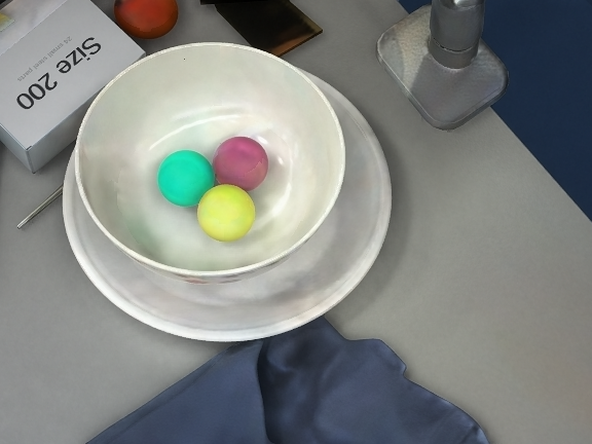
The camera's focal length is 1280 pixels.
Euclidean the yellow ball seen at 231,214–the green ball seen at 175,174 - 49 mm
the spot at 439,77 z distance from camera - 962 mm
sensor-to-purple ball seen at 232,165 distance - 877 mm
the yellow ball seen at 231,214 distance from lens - 860 mm
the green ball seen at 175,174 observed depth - 872 mm
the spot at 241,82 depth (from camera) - 910 mm
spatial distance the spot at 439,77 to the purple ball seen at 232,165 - 187 mm
